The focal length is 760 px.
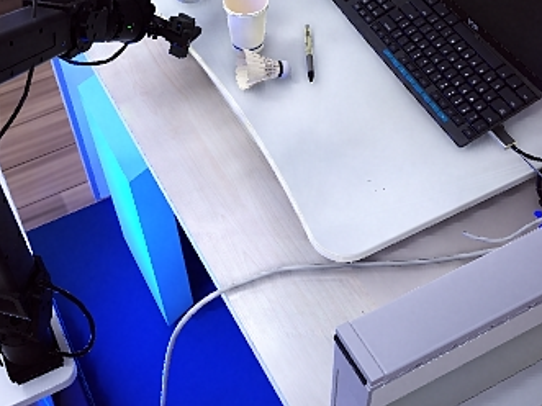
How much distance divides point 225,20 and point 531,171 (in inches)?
22.15

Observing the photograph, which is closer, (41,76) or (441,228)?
(441,228)

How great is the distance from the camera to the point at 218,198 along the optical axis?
113.9 centimetres

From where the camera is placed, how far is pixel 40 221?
81.40 inches

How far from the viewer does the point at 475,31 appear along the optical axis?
3.761 feet

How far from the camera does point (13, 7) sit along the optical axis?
8.713 ft

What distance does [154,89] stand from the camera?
4.228ft

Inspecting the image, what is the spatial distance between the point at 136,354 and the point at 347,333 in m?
1.371

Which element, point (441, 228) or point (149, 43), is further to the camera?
point (149, 43)

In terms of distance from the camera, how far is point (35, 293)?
0.871 metres

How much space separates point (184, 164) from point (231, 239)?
0.538ft

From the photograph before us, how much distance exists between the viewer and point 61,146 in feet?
7.340

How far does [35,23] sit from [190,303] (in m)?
1.193

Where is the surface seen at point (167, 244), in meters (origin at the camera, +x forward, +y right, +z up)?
(1.645, -0.223, -0.090)

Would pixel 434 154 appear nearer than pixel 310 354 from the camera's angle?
No

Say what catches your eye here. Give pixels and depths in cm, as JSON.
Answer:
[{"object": "white paper cup", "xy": [252, 23], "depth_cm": 119.5}, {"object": "white badminton shuttlecock", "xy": [257, 74], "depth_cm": 117.2}]

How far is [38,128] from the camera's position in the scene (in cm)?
228.5

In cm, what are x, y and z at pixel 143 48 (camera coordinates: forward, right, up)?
(135.5, -22.9, 27.7)
